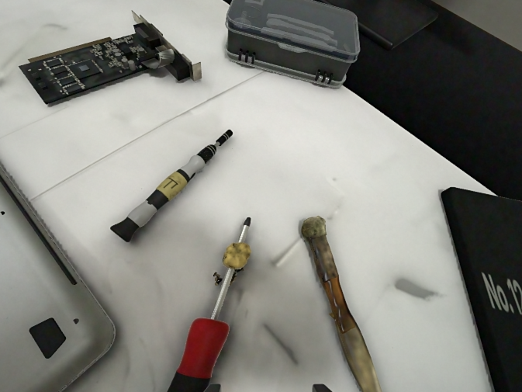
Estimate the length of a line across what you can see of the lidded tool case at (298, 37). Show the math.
Physical span ≈ 15.3 cm
Edges: (225, 18), (358, 53)
Span in pixels = √((358 − 225)² + (53 − 18)²) = 138 px
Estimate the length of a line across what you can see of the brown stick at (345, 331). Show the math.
Physical span ≈ 1.7 cm
Edges: (337, 334), (359, 327)
Span in pixels = √((359 − 337)² + (334 − 327)²) = 23 px
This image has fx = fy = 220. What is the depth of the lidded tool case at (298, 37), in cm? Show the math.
Depth = focal length × physical span / span in pixels = 220 × 15.3 / 138 = 24.4 cm
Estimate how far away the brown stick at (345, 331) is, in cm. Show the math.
Depth = focal length × physical span / span in pixels = 220 × 1.7 / 23 = 16.3 cm
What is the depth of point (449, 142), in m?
0.27
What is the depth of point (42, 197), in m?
0.18
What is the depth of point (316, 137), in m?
0.24
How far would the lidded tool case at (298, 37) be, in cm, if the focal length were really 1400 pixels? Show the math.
Depth = focal length × physical span / span in pixels = 1400 × 15.3 / 138 = 155.2 cm
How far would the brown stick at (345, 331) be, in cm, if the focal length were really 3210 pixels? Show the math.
Depth = focal length × physical span / span in pixels = 3210 × 1.7 / 23 = 237.3 cm
